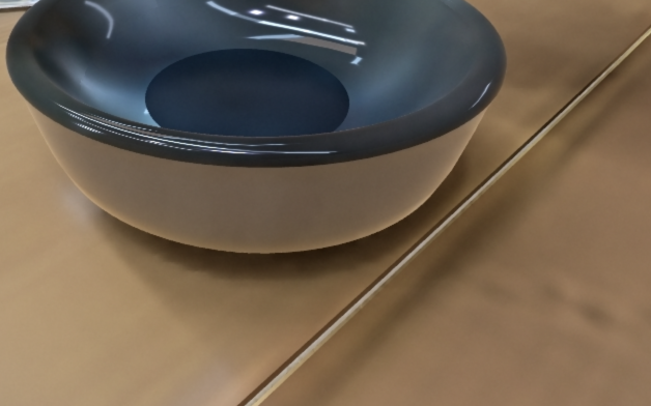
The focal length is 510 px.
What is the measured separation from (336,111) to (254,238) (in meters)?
0.04

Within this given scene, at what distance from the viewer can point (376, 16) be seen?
0.12 metres

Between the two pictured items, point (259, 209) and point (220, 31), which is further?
point (220, 31)

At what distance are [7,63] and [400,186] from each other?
0.07 metres

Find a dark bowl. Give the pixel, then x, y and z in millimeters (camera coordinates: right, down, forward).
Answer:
(136, 89), at (-41, -25, 103)

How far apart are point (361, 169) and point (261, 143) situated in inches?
0.53

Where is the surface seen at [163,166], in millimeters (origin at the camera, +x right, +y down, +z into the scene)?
(-21, -5, 63)

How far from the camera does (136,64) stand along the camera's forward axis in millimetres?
110

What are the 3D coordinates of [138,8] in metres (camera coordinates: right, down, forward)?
(-0.046, -0.048, 0.115)

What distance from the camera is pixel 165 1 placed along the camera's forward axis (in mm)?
120

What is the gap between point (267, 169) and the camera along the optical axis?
6.3 centimetres

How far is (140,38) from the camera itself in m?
0.11

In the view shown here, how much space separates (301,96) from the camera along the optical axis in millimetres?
108

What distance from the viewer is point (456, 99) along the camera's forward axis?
0.08 metres

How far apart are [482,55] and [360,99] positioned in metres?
0.03

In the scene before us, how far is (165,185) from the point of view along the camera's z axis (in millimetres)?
67

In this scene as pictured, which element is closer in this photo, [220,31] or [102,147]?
[102,147]
